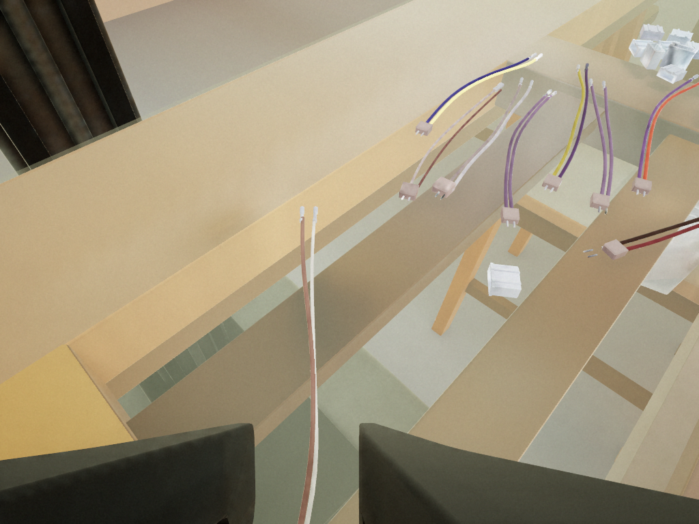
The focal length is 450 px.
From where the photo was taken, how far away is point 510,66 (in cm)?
22.1

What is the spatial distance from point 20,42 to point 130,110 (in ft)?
0.261

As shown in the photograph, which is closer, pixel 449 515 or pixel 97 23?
pixel 449 515

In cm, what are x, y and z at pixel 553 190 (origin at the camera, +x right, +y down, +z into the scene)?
(7.4, -2.6, 16.3)

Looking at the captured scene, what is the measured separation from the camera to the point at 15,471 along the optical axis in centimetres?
2.7

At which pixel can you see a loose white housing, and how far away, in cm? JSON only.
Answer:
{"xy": [653, 57], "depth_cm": 21.7}

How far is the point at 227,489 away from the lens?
0.054 m

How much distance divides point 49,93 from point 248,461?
344mm

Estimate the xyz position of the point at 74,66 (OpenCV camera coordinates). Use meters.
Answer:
(-0.197, -0.140, 0.322)

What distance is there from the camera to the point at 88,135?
0.342 meters

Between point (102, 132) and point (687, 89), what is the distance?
0.387 metres

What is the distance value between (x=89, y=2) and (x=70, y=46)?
0.033 meters

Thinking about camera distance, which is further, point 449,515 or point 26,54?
point 26,54

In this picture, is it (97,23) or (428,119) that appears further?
(97,23)

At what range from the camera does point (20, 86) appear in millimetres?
307

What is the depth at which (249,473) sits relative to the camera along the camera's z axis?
6.6 centimetres

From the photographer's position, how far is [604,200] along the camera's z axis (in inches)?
6.15

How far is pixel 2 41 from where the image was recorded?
287 mm
